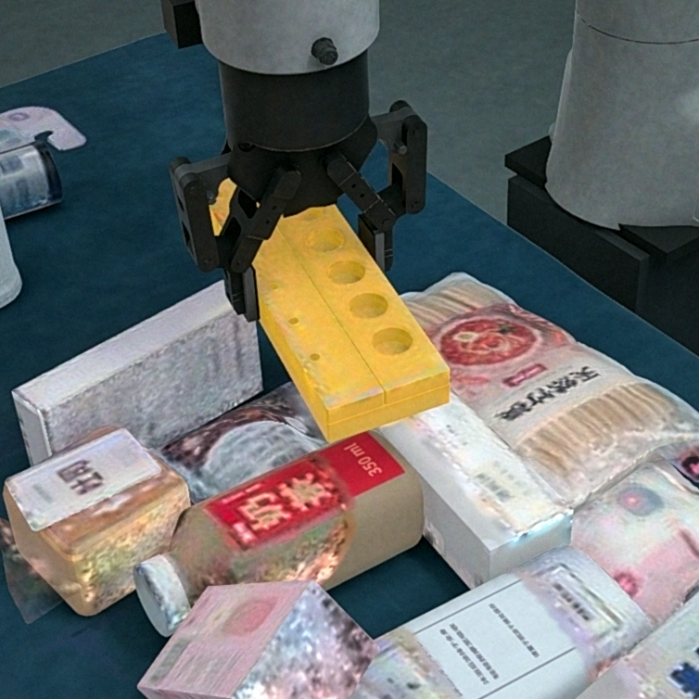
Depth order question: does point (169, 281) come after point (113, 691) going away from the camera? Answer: yes
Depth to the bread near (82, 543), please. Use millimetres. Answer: 761 mm
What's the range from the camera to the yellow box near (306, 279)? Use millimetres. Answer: 810 mm
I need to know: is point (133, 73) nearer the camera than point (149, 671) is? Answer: no
